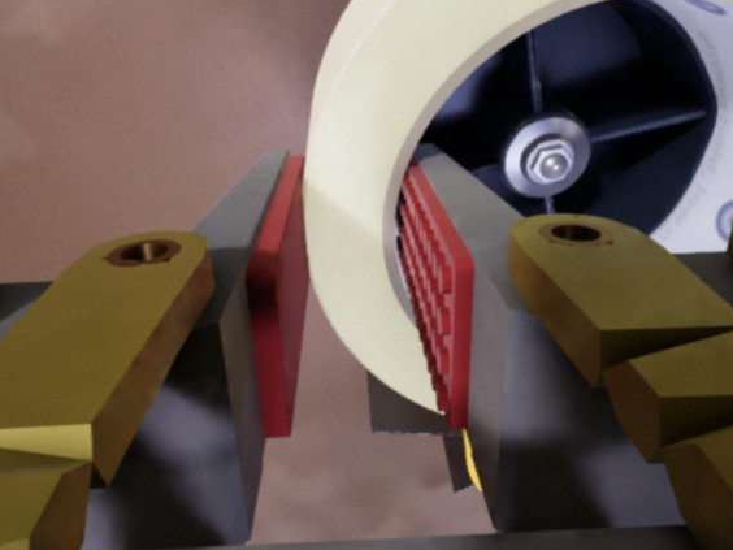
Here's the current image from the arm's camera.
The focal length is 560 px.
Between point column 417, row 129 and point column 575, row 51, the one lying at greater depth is point column 575, row 51.
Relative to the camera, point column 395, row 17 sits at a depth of 8cm.
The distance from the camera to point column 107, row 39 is 18cm.
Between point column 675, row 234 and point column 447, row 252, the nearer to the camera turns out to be point column 447, row 252.
